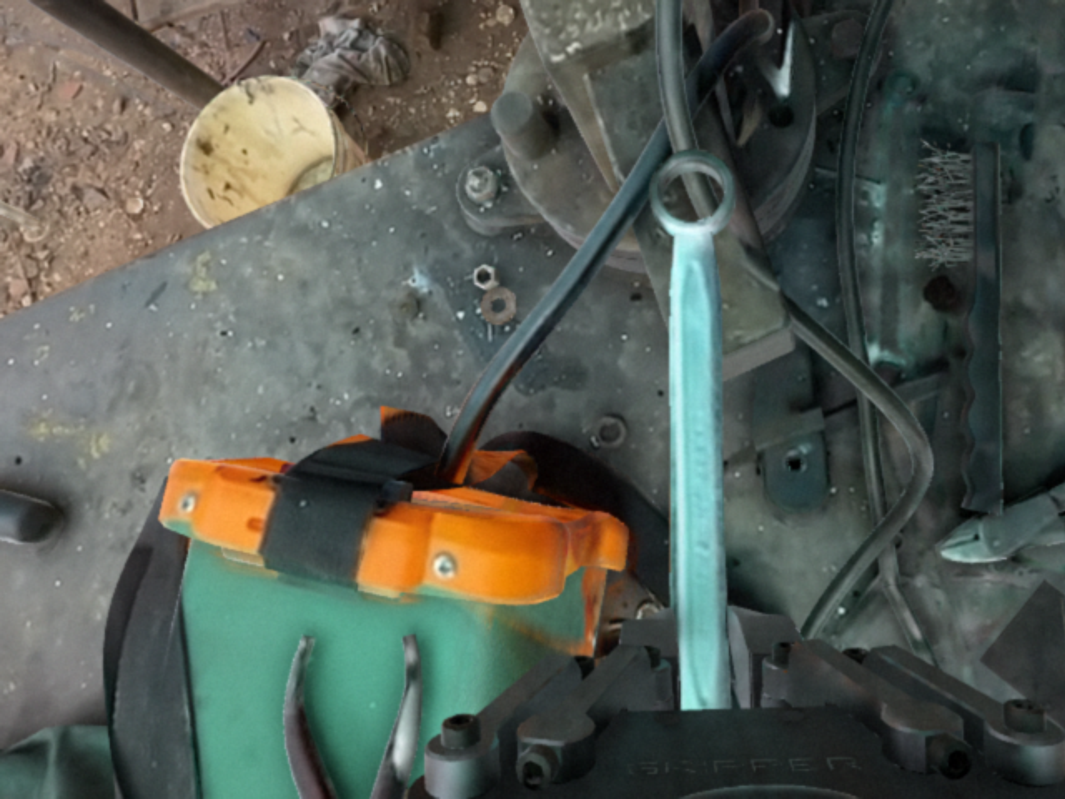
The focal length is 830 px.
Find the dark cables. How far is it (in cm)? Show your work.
Pixel: (465, 435)
Endpoints: (438, 477), (667, 131)
Size in pixels = √((667 − 438)² + (477 − 131)²) = 415 px
True size ≈ 16.2 cm
Distance = focal length × true size ÷ size in pixels = 830 × 16.2 ÷ 415 = 32.4 cm
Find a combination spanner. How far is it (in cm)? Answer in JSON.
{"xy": [689, 342], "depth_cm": 23.4}
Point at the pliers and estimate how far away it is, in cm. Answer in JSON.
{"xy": [964, 541], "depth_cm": 42.7}
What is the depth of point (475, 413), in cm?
32.9
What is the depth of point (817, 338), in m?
0.339
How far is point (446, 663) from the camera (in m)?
0.281
